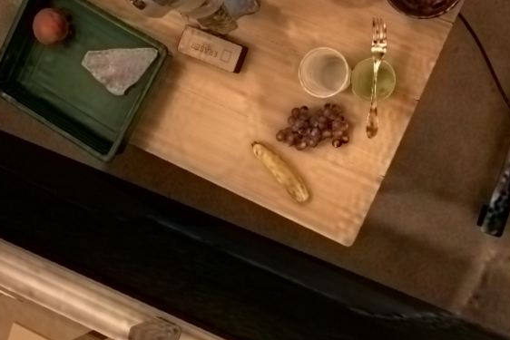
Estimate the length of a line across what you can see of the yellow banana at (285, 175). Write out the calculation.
True size ≈ 14.9 cm
Endpoints: (255, 140), (306, 199)
Size in pixels = √((306 − 255)² + (199 − 140)²) = 78 px
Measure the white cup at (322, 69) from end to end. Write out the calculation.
True size ≈ 8.8 cm
Endpoints: (311, 49), (335, 94)
Size in pixels = √((335 − 311)² + (94 − 49)²) = 51 px
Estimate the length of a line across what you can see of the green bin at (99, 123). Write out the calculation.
True size ≈ 33.2 cm
Endpoints: (8, 30), (145, 110)
Size in pixels = √((145 − 8)² + (110 − 30)²) = 159 px
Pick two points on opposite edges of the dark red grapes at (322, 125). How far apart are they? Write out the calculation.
True size ≈ 12.5 cm
Endpoints: (280, 130), (347, 123)
Size in pixels = √((347 − 280)² + (130 − 123)²) = 67 px
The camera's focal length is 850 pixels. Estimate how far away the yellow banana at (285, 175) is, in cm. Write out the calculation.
Distance = focal length × true size ÷ size in pixels = 850 × 14.9 ÷ 78 = 162.4 cm
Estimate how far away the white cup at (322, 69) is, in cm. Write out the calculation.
Distance = focal length × true size ÷ size in pixels = 850 × 8.8 ÷ 51 = 146.7 cm
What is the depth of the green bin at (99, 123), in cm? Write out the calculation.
Distance = focal length × true size ÷ size in pixels = 850 × 33.2 ÷ 159 = 177.5 cm
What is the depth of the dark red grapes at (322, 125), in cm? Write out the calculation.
Distance = focal length × true size ÷ size in pixels = 850 × 12.5 ÷ 67 = 158.6 cm
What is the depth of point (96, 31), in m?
1.744
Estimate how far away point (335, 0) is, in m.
1.561
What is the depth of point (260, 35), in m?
1.617
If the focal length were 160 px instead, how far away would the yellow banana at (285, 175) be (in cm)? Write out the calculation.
Distance = focal length × true size ÷ size in pixels = 160 × 14.9 ÷ 78 = 30.6 cm
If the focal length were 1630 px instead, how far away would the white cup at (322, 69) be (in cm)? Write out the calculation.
Distance = focal length × true size ÷ size in pixels = 1630 × 8.8 ÷ 51 = 281.3 cm
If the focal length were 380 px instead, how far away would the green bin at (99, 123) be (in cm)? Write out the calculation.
Distance = focal length × true size ÷ size in pixels = 380 × 33.2 ÷ 159 = 79.3 cm
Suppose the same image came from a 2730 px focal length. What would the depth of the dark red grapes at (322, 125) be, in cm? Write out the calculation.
Distance = focal length × true size ÷ size in pixels = 2730 × 12.5 ÷ 67 = 509.3 cm
